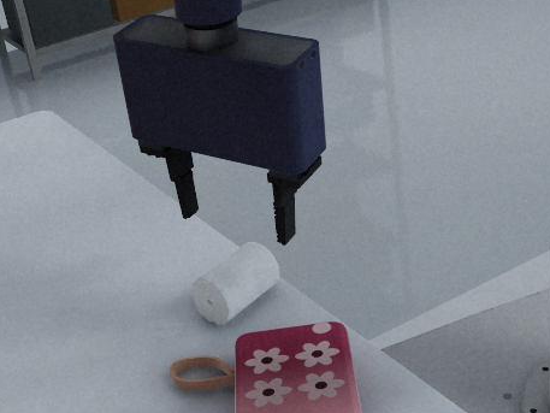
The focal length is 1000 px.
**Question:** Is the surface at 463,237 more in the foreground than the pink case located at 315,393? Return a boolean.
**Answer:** false

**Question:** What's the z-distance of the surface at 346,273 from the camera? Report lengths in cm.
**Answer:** I'd say 221 centimetres.

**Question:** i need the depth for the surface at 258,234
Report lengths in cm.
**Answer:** Maybe 242 centimetres.

